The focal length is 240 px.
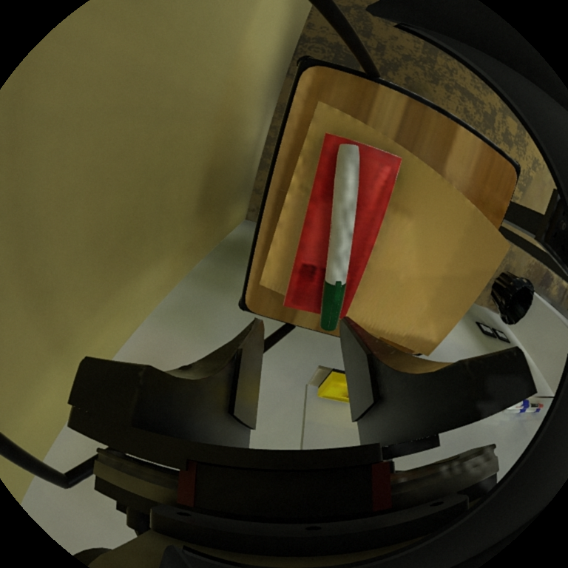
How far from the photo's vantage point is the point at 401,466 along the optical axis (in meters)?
0.255

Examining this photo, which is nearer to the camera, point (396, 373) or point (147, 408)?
point (147, 408)

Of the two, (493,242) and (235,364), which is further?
(493,242)

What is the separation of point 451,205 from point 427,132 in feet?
0.331

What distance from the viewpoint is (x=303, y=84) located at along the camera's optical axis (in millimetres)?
183

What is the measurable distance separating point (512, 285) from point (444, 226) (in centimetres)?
118.5

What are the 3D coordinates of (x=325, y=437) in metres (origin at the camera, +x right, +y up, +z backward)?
(0.060, -0.219, -0.287)

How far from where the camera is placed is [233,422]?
8.3 centimetres

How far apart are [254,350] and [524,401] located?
2.442 feet

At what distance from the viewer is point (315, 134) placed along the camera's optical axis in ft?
0.500

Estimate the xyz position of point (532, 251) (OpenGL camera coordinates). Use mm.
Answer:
(907, 120, -519)

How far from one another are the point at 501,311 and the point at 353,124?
132.6 centimetres

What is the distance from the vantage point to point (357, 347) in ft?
0.330

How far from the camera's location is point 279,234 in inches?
7.75

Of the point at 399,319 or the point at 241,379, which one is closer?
the point at 241,379

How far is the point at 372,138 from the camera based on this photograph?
14.7 cm

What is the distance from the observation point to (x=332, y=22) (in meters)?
0.096

